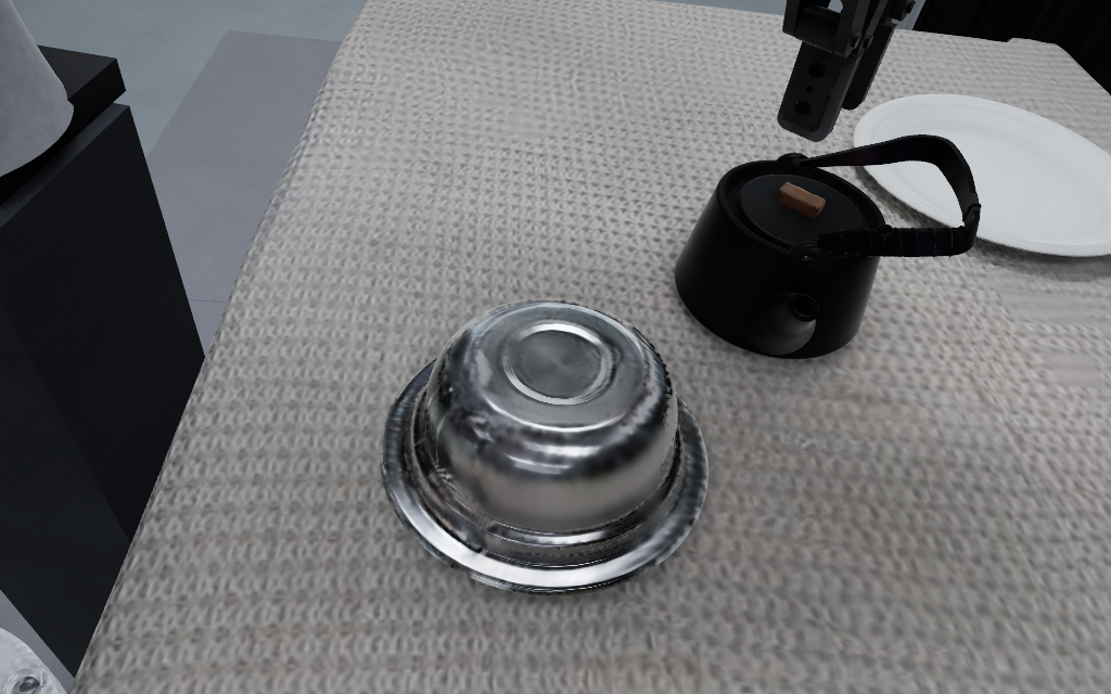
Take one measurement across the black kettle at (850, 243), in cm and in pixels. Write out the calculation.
Physical span ≈ 13.3 cm
Endpoints: (676, 285), (979, 213)
Span in pixels = √((979 − 676)² + (285 − 213)²) = 311 px
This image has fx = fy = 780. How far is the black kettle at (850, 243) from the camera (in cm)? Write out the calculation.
Depth = focal length × physical span / span in pixels = 780 × 13.3 / 311 = 33.4 cm
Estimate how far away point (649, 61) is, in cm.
56.9
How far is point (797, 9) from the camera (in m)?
0.27
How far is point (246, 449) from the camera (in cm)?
29.6
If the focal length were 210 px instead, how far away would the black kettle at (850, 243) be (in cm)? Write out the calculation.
Depth = focal length × physical span / span in pixels = 210 × 13.3 / 311 = 9.0 cm
